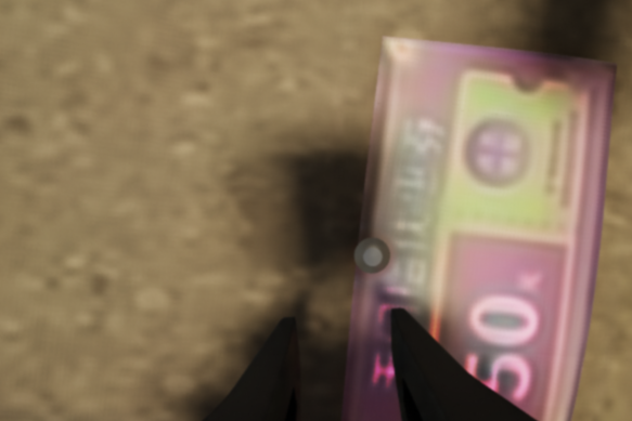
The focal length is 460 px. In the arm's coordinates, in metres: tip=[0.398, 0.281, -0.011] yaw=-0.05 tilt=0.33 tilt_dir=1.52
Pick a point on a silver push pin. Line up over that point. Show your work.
Silver push pin: at (375, 255)
Where the gripper would land: (340, 288)
Offset right in the picture ≈ 0.010 m
Offset up in the picture ≈ 0.011 m
Picture right, in the arm's axes = (cos(yaw), sin(yaw)) = (cos(-0.05), sin(-0.05)) = (0.999, -0.050)
Picture up, in the arm's axes = (-sin(yaw), cos(yaw)) = (0.050, 0.999)
Move = offset right * picture right + offset up * picture up = 0.010 * (0.999, -0.050) + 0.011 * (0.050, 0.999) = (0.011, 0.010) m
Target = tip + move = (0.398, 0.281) + (0.011, 0.010) = (0.409, 0.291) m
Distance to move = sqrt(0.011^2 + 0.010^2) = 0.015 m
Lined up already (within 0.02 m)? 0.015 < 0.02, so yes
